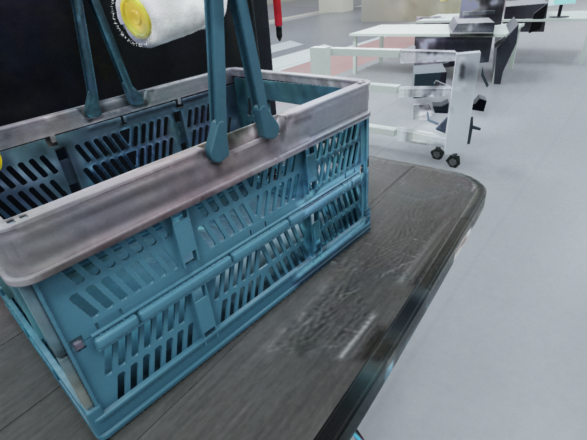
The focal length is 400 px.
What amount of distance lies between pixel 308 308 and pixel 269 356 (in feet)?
0.182

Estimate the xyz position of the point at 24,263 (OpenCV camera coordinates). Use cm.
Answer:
(-12.3, 2.0, 18.1)

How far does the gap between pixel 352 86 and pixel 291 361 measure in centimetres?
22.5

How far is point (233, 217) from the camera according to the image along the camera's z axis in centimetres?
45.4

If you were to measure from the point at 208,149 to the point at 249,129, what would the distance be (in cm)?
4.1

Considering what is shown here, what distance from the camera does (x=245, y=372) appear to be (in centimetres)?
27.8

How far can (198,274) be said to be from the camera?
10.34 inches

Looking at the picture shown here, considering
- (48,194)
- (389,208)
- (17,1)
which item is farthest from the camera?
(389,208)

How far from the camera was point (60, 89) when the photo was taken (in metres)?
0.379

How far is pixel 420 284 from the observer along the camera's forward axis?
342 mm

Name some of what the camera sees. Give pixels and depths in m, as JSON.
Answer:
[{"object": "blue basket", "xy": [131, 313], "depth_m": 0.233}]

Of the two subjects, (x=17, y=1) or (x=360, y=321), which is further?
(x=17, y=1)

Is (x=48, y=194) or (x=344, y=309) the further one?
(x=48, y=194)

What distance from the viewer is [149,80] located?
1.482 feet

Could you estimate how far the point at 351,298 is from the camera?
1.094 feet

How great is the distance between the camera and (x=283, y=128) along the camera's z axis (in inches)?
11.01

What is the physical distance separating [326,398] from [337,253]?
0.497 ft

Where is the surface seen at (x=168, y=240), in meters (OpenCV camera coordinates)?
(-0.075, 0.012, 0.240)
